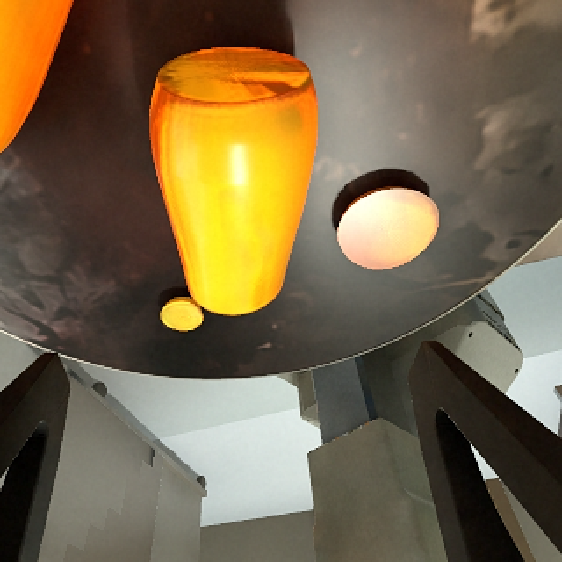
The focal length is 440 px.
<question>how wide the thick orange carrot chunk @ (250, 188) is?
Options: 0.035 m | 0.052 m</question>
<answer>0.052 m</answer>
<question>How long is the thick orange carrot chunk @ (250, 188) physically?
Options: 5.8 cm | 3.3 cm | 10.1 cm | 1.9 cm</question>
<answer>10.1 cm</answer>
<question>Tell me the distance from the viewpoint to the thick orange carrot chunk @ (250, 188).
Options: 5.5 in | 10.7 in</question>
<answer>5.5 in</answer>
